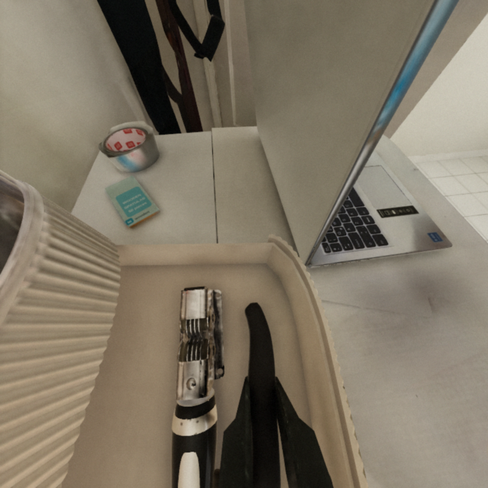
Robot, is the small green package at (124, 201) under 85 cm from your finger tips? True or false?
True
